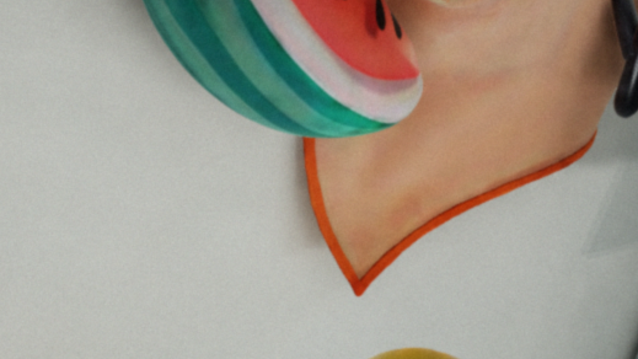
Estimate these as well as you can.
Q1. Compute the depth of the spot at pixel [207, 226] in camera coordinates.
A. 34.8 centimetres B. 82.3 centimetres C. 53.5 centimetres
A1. A.

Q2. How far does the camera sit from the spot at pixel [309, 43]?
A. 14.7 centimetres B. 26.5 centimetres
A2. B.

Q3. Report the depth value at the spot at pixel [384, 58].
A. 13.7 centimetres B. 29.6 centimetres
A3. B.

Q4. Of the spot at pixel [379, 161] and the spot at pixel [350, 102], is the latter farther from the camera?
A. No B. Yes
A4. A.

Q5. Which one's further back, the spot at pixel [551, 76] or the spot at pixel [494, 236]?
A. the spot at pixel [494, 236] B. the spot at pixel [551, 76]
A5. A.

